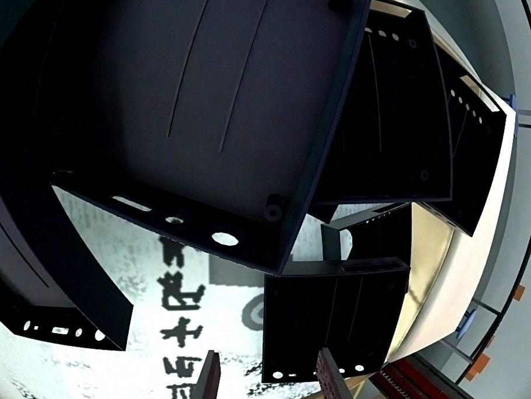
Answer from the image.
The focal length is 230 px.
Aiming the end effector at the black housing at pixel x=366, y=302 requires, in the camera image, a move up.
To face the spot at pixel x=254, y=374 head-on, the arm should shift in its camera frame down.
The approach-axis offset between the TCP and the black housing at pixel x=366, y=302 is 5 centimetres.
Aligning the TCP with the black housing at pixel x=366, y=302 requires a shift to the right.
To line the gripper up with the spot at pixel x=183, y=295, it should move 6 centimetres to the left and 3 centimetres up.
